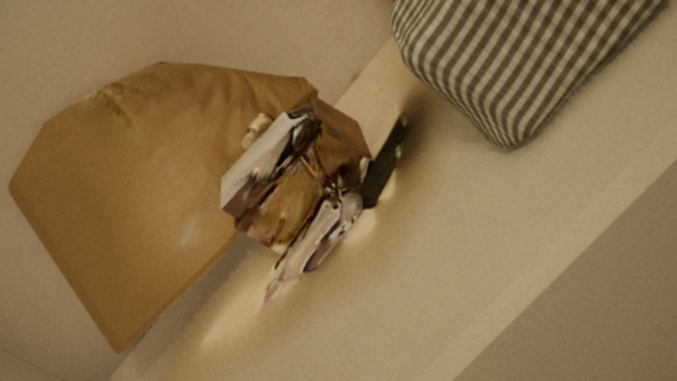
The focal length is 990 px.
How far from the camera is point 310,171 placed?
145.1 cm

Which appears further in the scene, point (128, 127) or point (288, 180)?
point (128, 127)

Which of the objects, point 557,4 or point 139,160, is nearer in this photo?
point 557,4

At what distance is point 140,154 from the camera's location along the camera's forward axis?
5.231 ft

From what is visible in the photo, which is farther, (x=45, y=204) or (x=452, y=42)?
(x=45, y=204)

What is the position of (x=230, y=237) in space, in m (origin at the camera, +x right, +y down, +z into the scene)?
(-0.176, 0.077, 1.606)

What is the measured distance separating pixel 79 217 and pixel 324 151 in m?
0.457

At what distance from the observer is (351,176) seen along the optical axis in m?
1.453

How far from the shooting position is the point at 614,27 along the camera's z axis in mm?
1052

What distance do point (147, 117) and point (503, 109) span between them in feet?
2.288

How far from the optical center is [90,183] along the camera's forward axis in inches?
63.37

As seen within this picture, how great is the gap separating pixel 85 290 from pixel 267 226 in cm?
36.2

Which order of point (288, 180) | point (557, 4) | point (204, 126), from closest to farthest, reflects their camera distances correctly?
point (557, 4), point (288, 180), point (204, 126)

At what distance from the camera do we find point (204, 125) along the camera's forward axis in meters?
1.579

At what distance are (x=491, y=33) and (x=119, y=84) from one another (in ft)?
2.485

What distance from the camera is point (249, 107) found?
1572mm

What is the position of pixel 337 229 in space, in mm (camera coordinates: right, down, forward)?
(-1, 56, 1409)

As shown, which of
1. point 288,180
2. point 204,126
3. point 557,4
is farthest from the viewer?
point 204,126

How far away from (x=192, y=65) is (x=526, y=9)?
0.700 metres

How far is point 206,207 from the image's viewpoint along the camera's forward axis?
159.3cm

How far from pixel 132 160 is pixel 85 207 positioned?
0.371ft

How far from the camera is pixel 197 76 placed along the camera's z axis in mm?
1586

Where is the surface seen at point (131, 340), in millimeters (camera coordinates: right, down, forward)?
(-344, 250, 1639)
